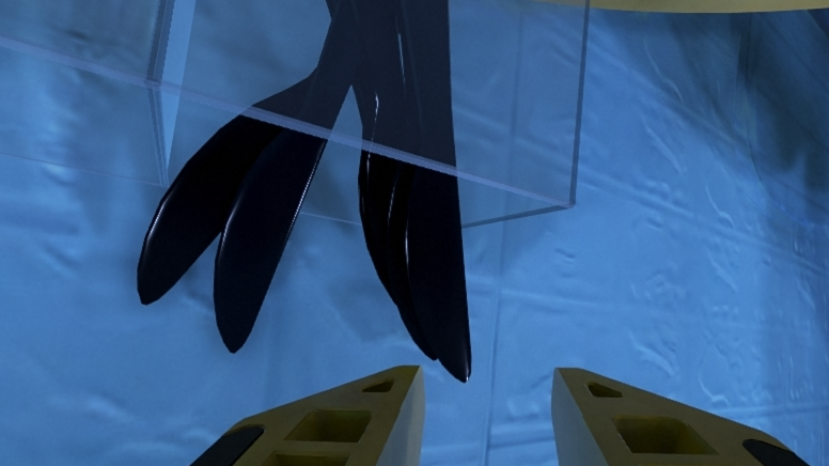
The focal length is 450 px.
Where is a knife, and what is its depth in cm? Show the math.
Position in the image: (433, 245)
Edge pixels: (407, 276), (464, 272)
Size in the image = √((464 − 407)² + (276 − 272)²) = 57 px
Physical size ≈ 1.7 cm
Depth = focal length × physical size ÷ size in the image = 450 × 1.7 ÷ 57 = 13.4 cm
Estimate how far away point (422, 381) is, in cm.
9.6
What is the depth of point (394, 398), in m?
0.078
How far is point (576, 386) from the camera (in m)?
0.080
